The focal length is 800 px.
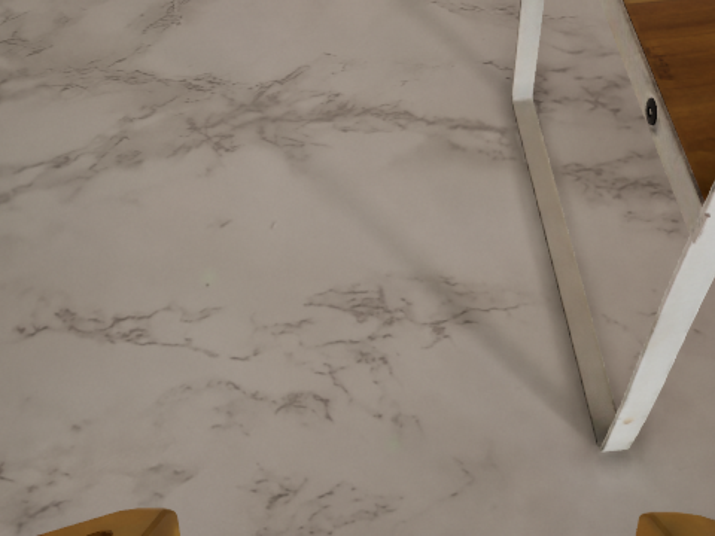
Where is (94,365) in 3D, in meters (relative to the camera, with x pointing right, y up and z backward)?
(-0.122, -0.045, -0.372)

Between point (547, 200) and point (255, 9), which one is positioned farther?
point (255, 9)

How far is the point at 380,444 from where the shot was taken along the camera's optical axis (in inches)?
13.44

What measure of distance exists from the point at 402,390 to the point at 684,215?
0.17 metres

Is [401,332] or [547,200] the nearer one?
[401,332]

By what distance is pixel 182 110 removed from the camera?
0.46 m

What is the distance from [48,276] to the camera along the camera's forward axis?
0.40m

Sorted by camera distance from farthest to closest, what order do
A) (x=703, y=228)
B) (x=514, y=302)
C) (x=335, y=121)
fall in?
(x=335, y=121) → (x=514, y=302) → (x=703, y=228)

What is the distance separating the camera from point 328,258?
0.40 metres

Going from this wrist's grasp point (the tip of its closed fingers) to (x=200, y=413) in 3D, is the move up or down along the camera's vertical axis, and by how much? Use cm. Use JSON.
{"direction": "down", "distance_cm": 3.4}

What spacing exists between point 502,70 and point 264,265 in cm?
18.2

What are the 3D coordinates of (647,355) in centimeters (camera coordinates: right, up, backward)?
(9.5, -2.9, -25.9)

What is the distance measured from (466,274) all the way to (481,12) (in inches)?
7.45

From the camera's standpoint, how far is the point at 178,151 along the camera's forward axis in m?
0.44

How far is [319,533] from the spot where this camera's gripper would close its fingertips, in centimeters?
24.6

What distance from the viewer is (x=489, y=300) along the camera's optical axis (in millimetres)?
375

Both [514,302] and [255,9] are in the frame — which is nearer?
[514,302]

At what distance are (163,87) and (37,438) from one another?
0.708 feet

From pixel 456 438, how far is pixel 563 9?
0.28 metres

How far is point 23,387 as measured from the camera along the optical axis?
36.9cm

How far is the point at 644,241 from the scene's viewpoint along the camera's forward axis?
38.7 centimetres

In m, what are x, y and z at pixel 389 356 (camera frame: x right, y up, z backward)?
(0.015, -0.041, -0.363)

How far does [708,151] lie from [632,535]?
6.79 inches

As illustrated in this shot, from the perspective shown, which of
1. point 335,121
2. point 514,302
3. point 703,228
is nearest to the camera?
point 703,228

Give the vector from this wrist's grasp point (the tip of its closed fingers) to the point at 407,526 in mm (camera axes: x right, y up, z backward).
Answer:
(14, -74, -232)

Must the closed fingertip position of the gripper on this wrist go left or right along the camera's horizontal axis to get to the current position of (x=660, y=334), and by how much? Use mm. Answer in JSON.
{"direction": "right", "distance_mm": 90}

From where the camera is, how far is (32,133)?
45.6 cm
